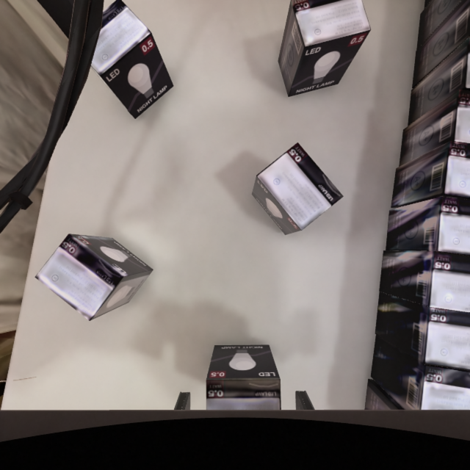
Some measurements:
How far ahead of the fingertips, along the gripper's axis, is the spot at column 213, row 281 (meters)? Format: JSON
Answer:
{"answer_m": 0.052}
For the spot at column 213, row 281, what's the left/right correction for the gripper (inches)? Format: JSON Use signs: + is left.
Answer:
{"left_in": 1.0}
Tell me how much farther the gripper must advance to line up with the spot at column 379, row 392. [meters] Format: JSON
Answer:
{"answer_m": 0.031}
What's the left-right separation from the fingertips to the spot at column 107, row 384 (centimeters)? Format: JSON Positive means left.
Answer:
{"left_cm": 12.1}
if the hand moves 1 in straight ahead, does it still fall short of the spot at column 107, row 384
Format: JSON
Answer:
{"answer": true}
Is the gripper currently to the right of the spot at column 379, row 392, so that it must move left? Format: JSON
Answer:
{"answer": false}
